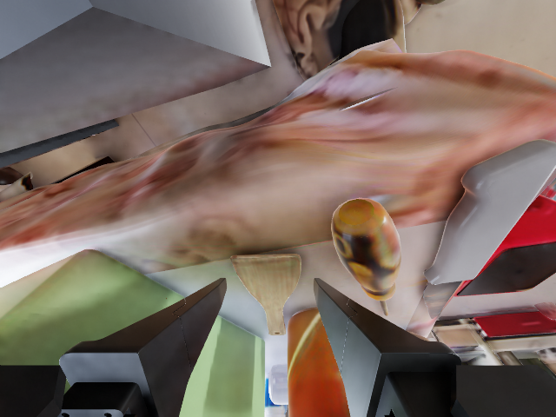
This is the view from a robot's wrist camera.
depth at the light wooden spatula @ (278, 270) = 0.138 m
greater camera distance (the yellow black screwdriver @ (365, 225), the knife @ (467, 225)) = the knife
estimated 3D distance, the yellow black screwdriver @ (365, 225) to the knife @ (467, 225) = 0.073 m
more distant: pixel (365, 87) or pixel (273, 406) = pixel (273, 406)
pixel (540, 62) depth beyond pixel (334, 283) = 0.248 m
